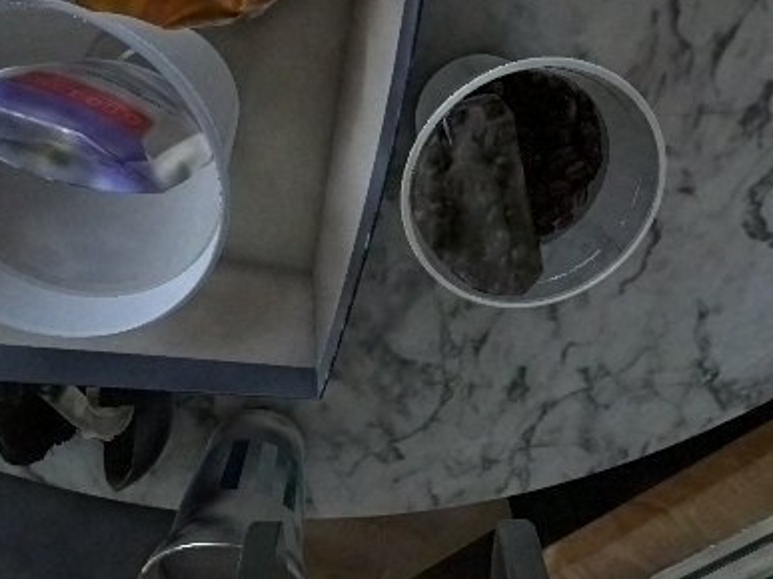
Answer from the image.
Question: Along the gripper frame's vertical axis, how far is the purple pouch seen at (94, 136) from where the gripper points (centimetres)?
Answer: up: 6.2 centimetres

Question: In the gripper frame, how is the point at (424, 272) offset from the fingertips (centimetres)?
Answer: right: 2.8 centimetres; down: 5.0 centimetres; forward: 24.7 centimetres

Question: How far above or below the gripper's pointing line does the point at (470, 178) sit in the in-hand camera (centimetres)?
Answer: up: 4.6 centimetres

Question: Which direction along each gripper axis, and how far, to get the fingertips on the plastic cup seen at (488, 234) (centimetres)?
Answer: right: 4.0 centimetres; up: 2.3 centimetres; forward: 12.2 centimetres

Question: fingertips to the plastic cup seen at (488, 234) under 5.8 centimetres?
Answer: no

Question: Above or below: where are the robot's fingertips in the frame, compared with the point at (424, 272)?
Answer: below

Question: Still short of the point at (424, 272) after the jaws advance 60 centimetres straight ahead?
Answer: no

